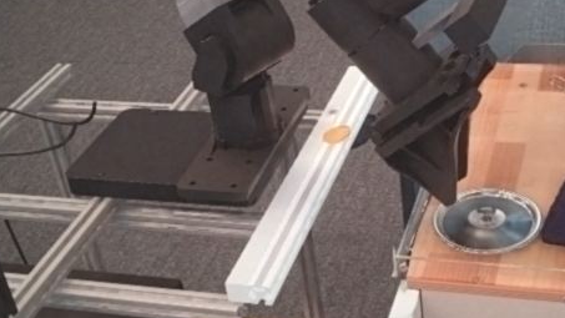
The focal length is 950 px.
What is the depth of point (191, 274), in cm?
165.5
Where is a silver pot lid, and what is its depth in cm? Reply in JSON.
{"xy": [487, 217], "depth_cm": 81.9}
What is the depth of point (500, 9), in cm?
71.9
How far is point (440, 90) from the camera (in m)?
0.731
